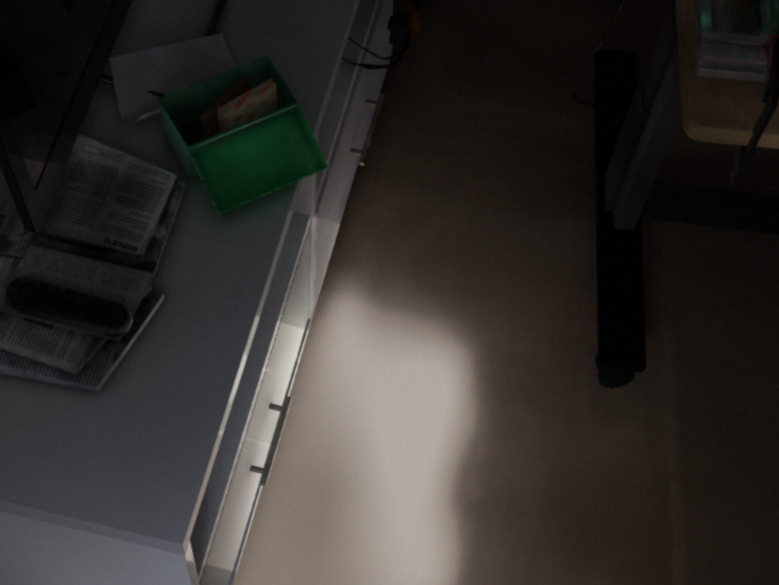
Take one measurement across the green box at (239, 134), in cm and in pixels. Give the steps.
Physical size ≈ 15.6 cm
Opposite edges: (179, 160), (301, 108)
Apparent size = √((301 − 179)² + (160 − 108)²) = 133 px
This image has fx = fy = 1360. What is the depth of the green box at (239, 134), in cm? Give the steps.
Depth = focal length × physical size ÷ apparent size = 1360 × 15.6 ÷ 133 = 159.5 cm
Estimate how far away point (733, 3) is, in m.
1.67
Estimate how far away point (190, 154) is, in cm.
156.1
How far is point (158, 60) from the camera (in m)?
1.66
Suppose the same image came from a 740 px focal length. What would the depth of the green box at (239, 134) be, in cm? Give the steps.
Depth = focal length × physical size ÷ apparent size = 740 × 15.6 ÷ 133 = 86.8 cm
